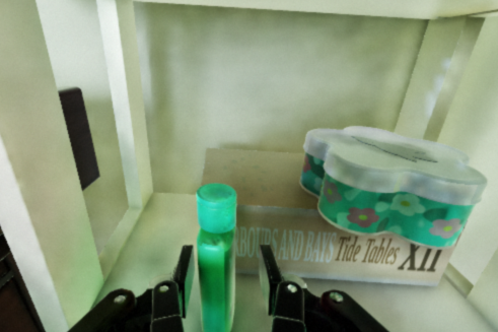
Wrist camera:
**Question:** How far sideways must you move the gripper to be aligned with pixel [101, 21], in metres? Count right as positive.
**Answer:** -0.107

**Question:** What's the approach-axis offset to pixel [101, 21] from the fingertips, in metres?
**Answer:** 0.079

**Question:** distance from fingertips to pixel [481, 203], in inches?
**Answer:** 15.0

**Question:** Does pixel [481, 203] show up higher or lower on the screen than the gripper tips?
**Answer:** higher

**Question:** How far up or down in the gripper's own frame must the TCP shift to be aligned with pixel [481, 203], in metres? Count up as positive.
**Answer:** -0.023

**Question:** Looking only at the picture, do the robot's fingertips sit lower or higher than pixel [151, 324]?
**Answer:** higher

